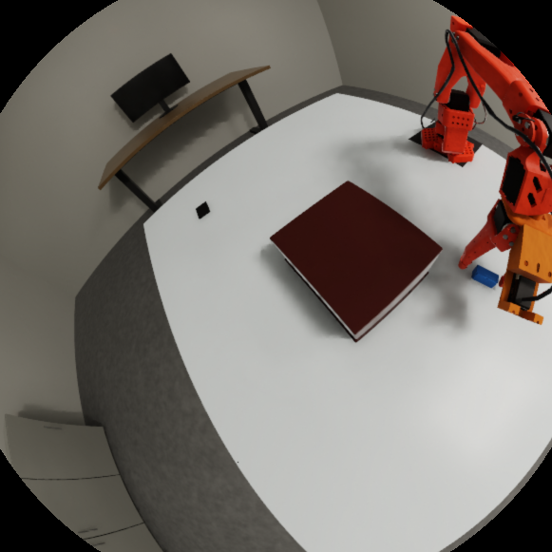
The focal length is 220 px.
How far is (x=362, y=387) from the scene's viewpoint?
0.184 meters

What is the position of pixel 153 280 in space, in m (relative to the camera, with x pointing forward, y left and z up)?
(1.514, 0.932, -0.032)

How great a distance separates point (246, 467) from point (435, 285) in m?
0.287

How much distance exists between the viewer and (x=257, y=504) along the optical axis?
2.100ft

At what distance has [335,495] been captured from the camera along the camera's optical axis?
13.6cm

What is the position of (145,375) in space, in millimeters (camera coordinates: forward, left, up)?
(1162, 842, -639)

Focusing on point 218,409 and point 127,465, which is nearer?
point 218,409

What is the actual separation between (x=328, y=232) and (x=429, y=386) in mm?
185

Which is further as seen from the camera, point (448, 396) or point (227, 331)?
point (227, 331)

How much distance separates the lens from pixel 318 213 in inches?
8.92

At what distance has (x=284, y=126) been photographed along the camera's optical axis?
1.479ft

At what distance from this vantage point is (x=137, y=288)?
155.9cm

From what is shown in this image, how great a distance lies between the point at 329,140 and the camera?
0.369 metres

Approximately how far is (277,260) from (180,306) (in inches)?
6.29

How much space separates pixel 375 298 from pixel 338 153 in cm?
29.4

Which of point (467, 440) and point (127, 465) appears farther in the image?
point (127, 465)

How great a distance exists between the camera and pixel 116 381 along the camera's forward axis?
123.0cm
